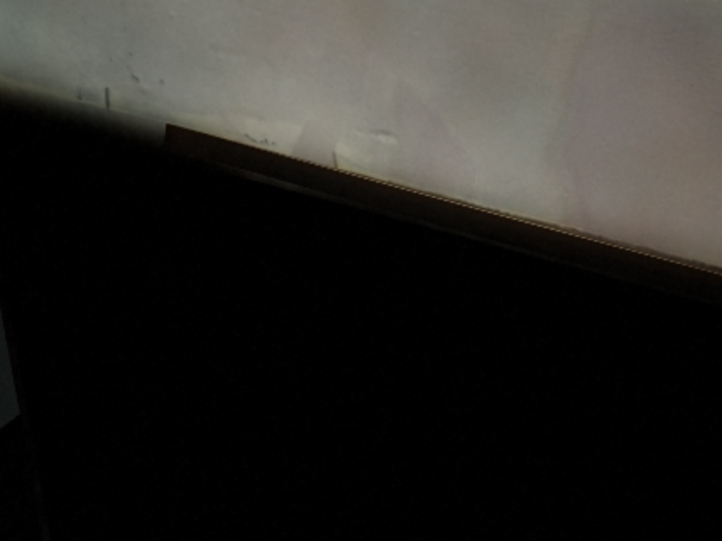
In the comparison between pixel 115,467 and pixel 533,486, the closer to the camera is pixel 533,486.
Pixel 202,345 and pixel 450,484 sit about 0.39 m from each other.
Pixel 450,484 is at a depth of 2.64 m.
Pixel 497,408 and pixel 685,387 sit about 0.27 m from each other.
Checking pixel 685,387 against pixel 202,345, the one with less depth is pixel 685,387.
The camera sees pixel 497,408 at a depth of 2.53 m.
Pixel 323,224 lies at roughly 2.51 m from the camera.
